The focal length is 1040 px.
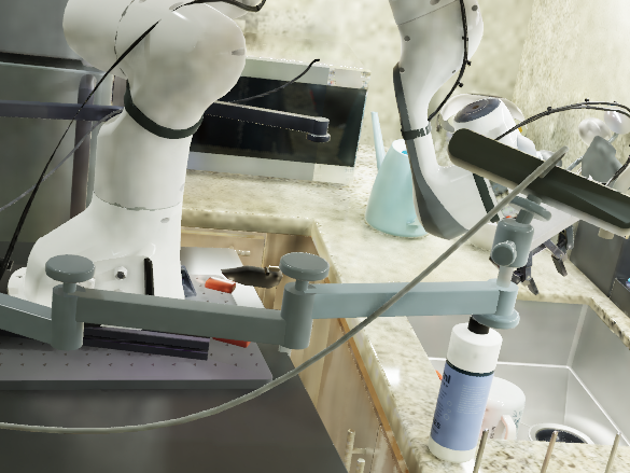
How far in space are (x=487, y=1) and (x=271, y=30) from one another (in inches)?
21.36

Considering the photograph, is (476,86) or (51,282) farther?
(476,86)

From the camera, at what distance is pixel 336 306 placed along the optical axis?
2.857 feet

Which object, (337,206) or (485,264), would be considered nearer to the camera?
(485,264)

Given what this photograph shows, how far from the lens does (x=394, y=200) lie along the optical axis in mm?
2099

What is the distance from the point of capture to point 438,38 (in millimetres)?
1391

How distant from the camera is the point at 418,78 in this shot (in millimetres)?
1422

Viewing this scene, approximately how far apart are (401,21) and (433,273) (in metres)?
0.66

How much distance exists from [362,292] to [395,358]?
0.75 m

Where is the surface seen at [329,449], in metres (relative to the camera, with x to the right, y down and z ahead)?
(0.015, 0.233, 1.131)

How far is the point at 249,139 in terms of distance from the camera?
7.552 feet

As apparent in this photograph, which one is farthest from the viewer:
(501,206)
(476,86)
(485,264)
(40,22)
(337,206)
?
(476,86)

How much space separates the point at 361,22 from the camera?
2620 mm

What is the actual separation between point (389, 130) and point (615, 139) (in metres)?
0.74

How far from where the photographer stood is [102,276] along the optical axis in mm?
1235

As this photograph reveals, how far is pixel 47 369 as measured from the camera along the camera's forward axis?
1171 millimetres

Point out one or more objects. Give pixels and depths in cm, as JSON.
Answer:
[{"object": "white bottle", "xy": [456, 401], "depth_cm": 131.8}]

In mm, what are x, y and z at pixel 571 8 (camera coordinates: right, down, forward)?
(582, -520, 2450)
